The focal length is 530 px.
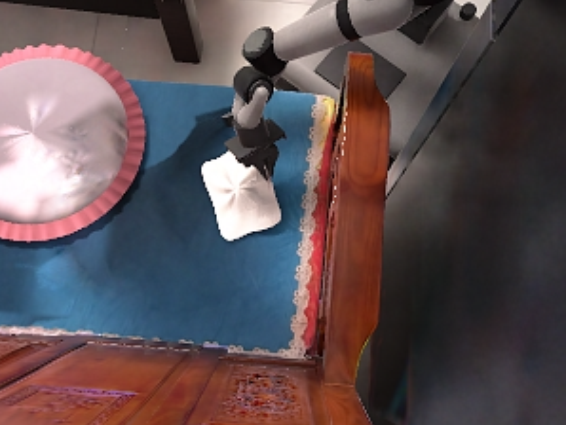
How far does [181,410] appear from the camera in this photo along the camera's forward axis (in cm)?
62.2

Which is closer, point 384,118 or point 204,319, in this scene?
point 384,118

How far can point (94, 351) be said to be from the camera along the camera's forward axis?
0.873m

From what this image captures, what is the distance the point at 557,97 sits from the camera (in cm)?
53.5

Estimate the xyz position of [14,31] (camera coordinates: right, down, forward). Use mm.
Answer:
(-832, -558, 1674)

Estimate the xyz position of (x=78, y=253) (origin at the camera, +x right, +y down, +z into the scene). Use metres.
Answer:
(-0.413, 0.084, 1.070)

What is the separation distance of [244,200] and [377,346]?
1.774 feet

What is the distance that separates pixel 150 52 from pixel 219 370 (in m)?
1.159

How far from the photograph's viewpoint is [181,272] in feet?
3.476

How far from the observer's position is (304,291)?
1.050 metres

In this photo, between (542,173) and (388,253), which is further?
(388,253)

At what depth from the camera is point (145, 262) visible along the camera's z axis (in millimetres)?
1065

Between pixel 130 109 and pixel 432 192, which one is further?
pixel 130 109

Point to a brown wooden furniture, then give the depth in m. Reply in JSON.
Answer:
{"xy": [359, 196], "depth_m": 0.866}

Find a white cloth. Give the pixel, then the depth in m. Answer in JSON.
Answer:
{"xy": [245, 192], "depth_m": 1.069}

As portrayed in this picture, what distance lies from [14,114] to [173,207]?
1.232 ft

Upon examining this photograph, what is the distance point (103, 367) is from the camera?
78.2 cm

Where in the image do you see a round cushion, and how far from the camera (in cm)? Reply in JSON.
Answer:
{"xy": [4, 135], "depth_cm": 108.4}

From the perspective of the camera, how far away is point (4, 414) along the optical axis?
1.832 feet

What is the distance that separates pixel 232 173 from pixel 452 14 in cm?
83.6
